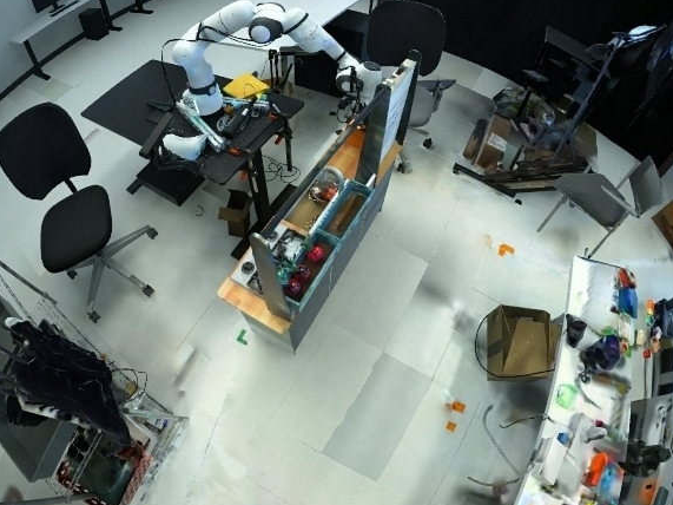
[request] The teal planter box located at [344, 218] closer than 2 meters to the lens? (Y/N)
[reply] Y
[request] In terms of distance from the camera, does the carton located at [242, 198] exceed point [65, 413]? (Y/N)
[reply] Y
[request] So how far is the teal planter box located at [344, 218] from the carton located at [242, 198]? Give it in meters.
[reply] Straight line: 0.9 meters.
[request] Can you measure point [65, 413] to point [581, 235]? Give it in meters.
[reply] ~3.0 meters
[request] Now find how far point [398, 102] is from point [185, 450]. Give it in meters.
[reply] approx 1.9 meters
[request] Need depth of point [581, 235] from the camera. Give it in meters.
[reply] Looks like 2.2 meters.
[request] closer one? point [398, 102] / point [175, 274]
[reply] Looks like point [398, 102].
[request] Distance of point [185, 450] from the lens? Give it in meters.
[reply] Around 1.4 meters.
